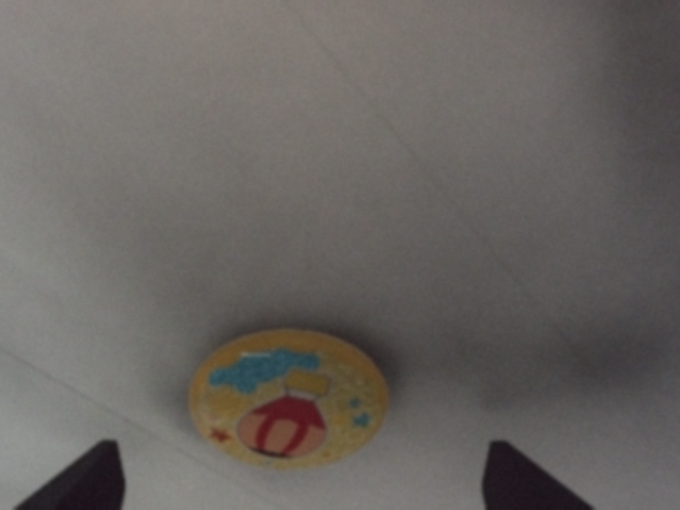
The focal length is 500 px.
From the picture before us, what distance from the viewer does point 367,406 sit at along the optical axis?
0.355ft

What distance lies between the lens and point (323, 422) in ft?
0.359

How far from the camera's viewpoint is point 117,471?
0.318 feet

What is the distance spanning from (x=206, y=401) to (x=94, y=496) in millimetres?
27

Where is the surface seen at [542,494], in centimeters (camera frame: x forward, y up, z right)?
(8.2, -3.8, 3.2)

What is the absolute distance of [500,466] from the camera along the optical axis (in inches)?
3.83

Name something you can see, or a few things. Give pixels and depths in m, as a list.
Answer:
- round yellow badge (259,395): 0.103 m

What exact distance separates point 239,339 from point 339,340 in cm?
2.0

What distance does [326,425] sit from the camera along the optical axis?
0.361 feet

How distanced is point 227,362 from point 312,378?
0.057ft

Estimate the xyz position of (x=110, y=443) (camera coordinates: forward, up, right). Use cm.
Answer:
(9.4, -3.6, -4.4)

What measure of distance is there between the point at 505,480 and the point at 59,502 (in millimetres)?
76

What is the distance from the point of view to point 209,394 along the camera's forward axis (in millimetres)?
103

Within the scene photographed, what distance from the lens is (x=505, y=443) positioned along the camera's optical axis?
0.100 m

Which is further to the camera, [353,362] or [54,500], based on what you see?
[353,362]

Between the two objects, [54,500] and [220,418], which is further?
[220,418]

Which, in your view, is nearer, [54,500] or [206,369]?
[54,500]

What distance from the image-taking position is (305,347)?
0.324ft
